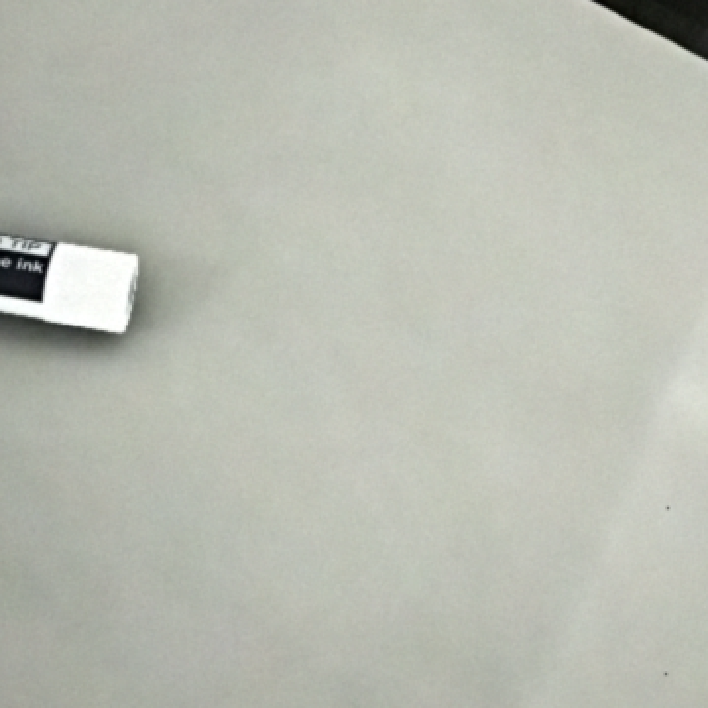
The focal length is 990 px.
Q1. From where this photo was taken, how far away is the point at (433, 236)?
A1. 28.0 cm

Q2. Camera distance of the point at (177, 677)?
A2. 19.6 cm

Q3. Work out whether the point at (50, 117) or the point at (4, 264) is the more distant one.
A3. The point at (50, 117)

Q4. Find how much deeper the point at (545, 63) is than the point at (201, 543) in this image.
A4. 12.7 cm

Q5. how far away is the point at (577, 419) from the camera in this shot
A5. 25.3 cm

